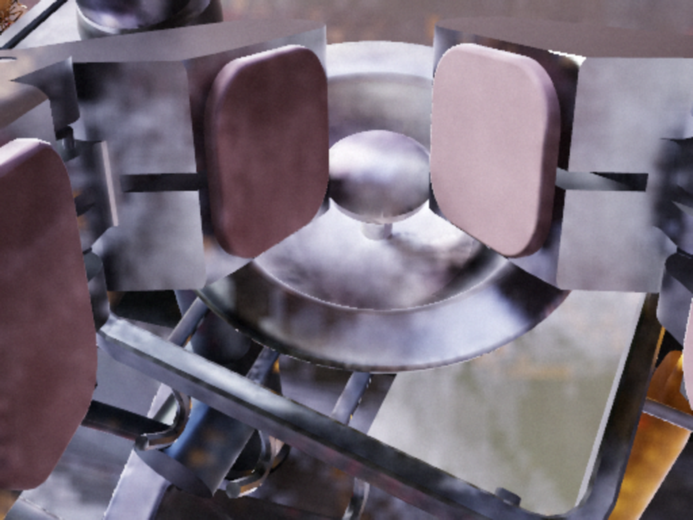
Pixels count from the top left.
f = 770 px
The depth of the point at (x=222, y=190) is 0.108 m.
For the point at (x=110, y=0) versus the point at (x=605, y=142), the deeper object is the point at (x=110, y=0).
Between the point at (x=631, y=156) and the point at (x=552, y=351), the lens is nearest to the point at (x=631, y=156).
Between the point at (x=458, y=29) and the point at (x=348, y=245), the more distant from the lens is the point at (x=348, y=245).
